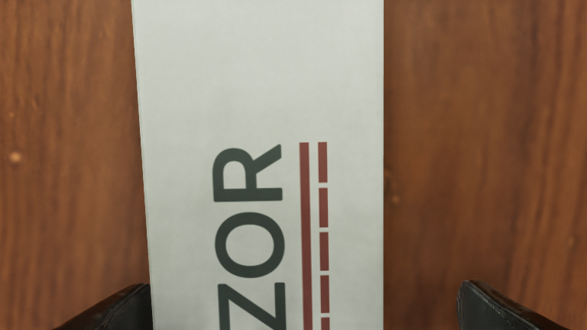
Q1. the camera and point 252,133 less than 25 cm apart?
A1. Yes.

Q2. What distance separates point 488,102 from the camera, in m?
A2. About 0.162 m from the camera.

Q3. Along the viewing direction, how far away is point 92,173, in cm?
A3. Close to 16.6 cm.

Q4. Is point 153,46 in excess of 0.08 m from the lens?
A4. Yes.

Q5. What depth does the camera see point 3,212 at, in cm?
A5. Around 16.8 cm.

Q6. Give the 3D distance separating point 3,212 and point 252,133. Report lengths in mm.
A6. About 89 mm, straight-line.

